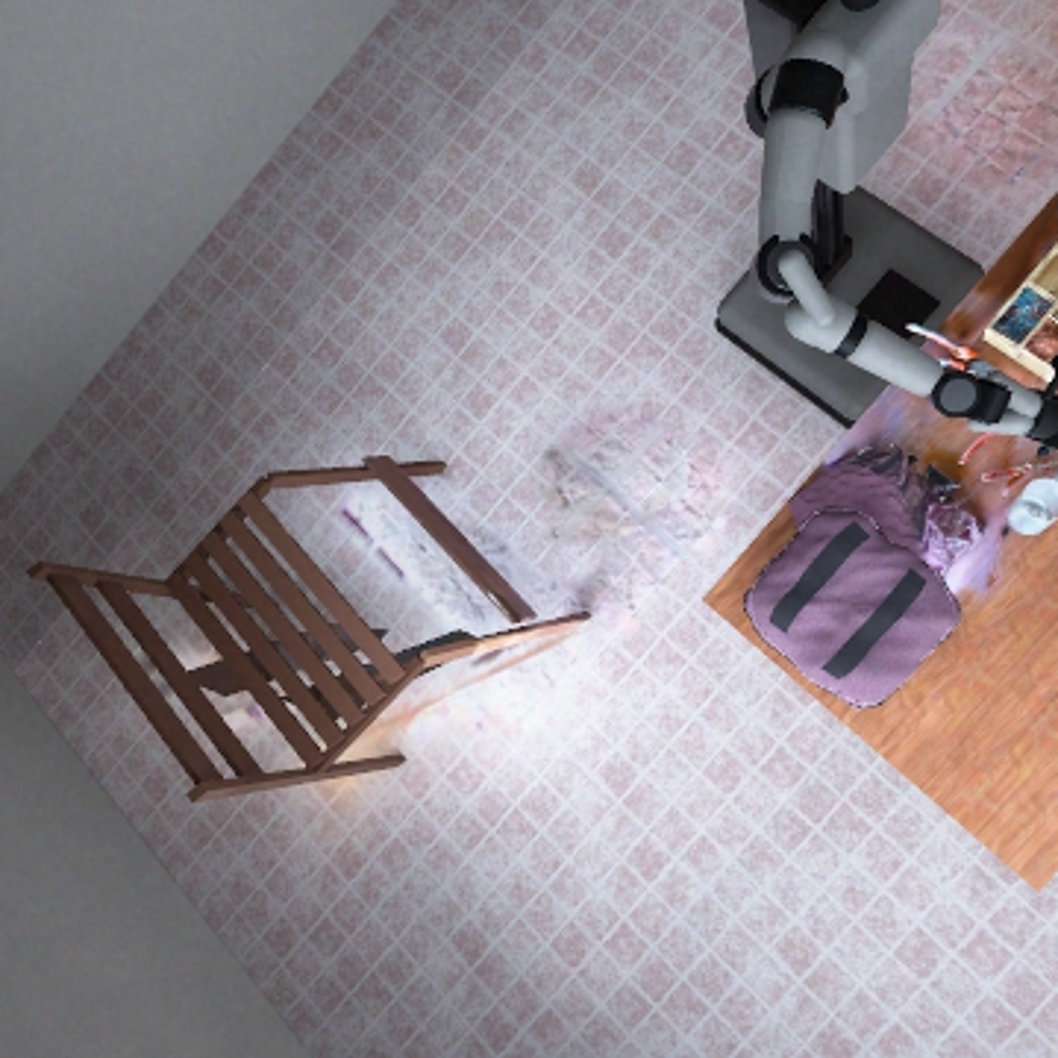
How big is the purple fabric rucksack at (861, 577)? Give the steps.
Physical size: about 42.7 cm
Edge pixels: (790, 661), (946, 479)
Size in the image = sqrt((946 - 790)^2 + (661 - 479)^2) = 240 px
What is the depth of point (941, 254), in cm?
229.2
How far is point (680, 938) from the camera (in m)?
2.398
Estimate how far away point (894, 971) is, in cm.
225.5
